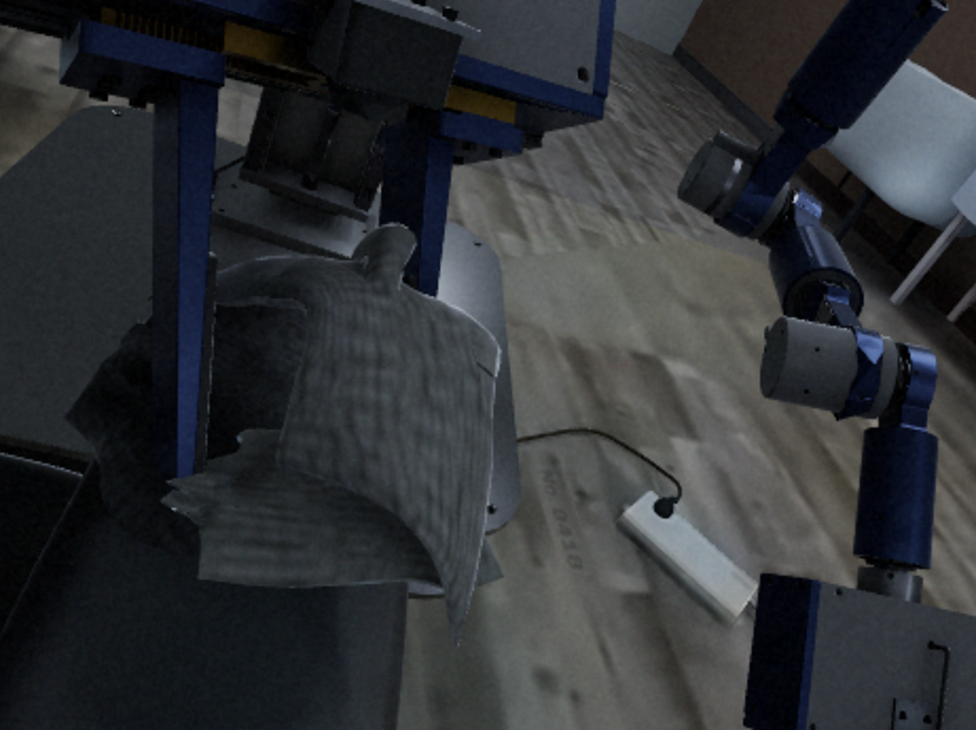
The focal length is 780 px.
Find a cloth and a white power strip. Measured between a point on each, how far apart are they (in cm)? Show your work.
Cloth: at (369, 415), depth ≈ 16.4 cm
White power strip: at (678, 553), depth ≈ 126.0 cm
Gap across the image ≈ 39.1 cm
Depth gap = 126.0 − 16.4 = 109.6 cm
Straight-line distance = √(gap across the image² + depth gap²) = √(39.1² + 109.6²) = 116.4 cm
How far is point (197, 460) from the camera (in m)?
0.172
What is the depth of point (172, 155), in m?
0.168
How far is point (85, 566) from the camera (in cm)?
18.4
